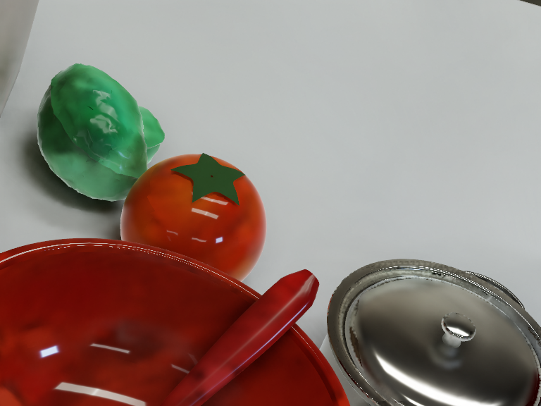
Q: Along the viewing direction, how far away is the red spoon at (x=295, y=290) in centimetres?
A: It's about 74.5cm away.
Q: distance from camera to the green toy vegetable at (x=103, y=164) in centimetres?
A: I'd estimate 82.9cm.
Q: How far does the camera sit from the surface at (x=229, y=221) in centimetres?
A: I'd say 80.7cm.
